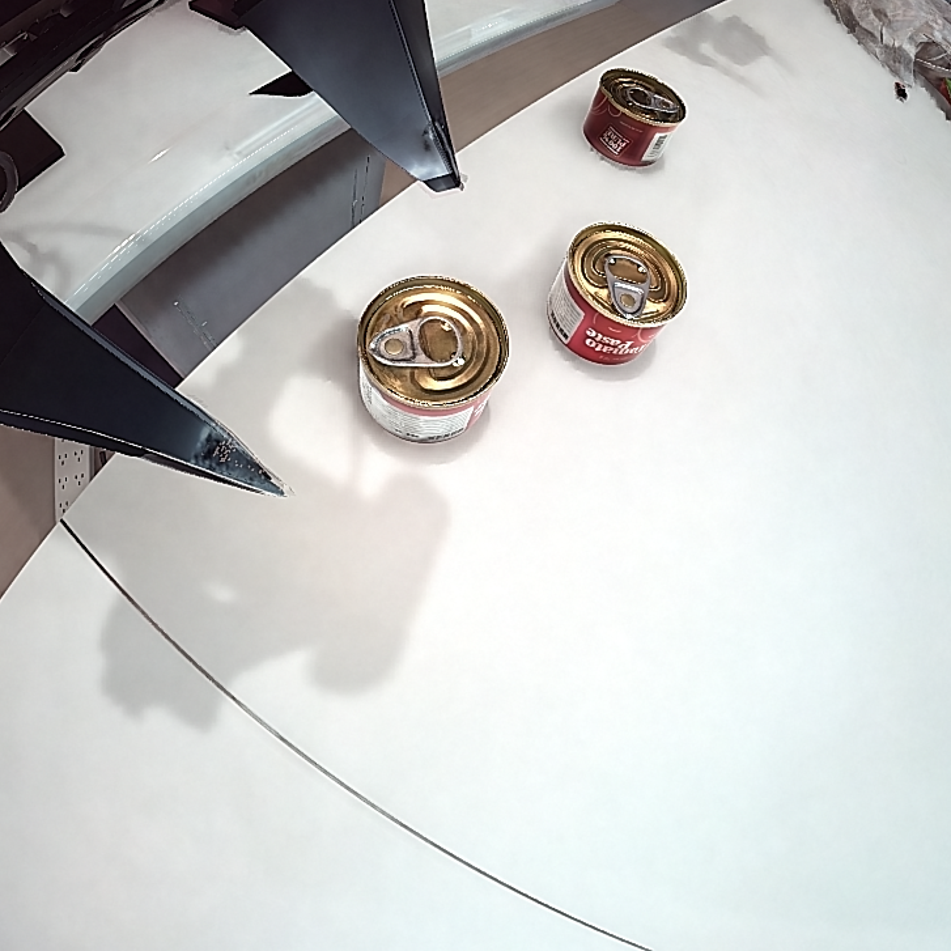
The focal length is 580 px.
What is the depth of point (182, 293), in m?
0.48
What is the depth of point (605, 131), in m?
0.30
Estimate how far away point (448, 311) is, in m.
0.21
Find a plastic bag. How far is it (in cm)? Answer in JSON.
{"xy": [896, 41], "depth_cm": 53.3}
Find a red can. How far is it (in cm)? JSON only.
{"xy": [441, 376], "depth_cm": 19.9}
